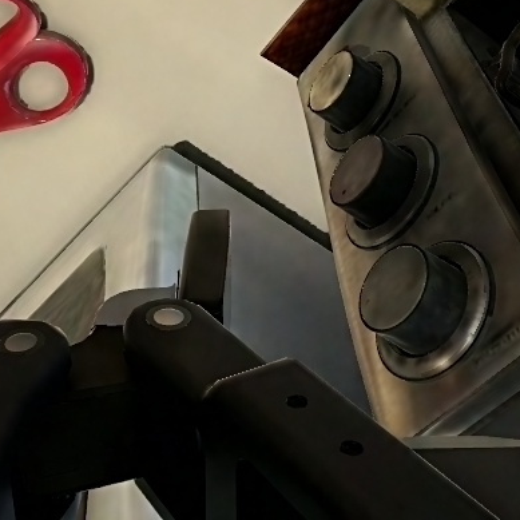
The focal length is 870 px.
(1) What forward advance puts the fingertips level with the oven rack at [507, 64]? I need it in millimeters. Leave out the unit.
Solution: 124
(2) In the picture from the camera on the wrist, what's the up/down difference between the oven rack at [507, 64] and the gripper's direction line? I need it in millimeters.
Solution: up: 4
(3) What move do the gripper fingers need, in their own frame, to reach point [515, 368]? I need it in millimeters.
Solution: right: 40, then down: 59, then forward: 44
